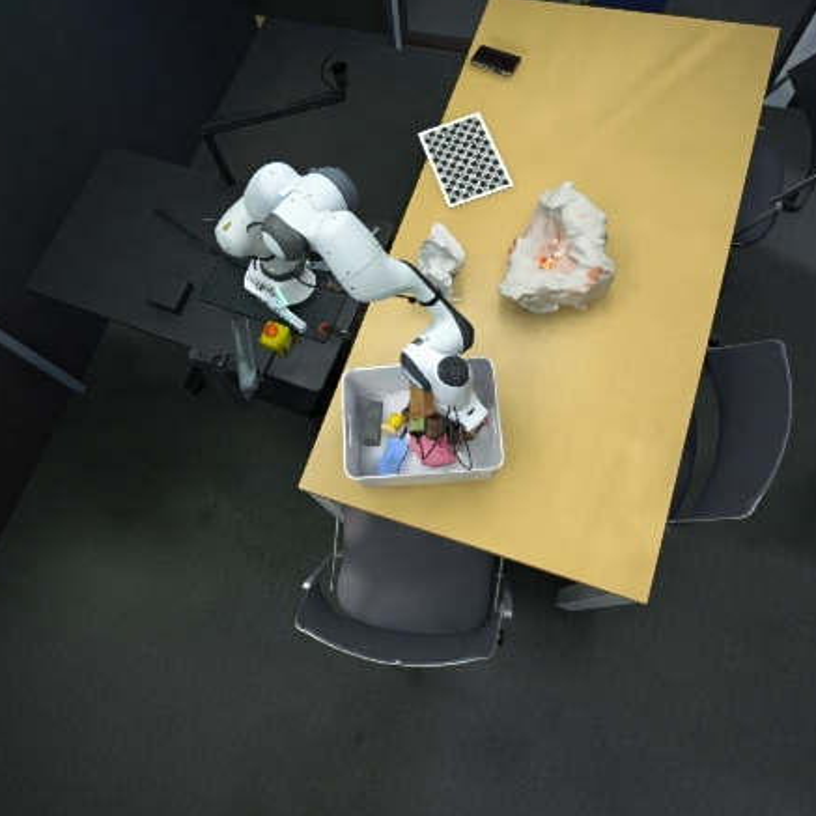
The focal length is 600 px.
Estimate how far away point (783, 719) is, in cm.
216.3
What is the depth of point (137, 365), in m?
2.980
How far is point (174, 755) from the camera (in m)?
2.405
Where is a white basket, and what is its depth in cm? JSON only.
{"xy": [365, 389], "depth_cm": 165.7}
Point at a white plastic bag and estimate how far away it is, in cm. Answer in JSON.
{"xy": [564, 221], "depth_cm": 159.4}
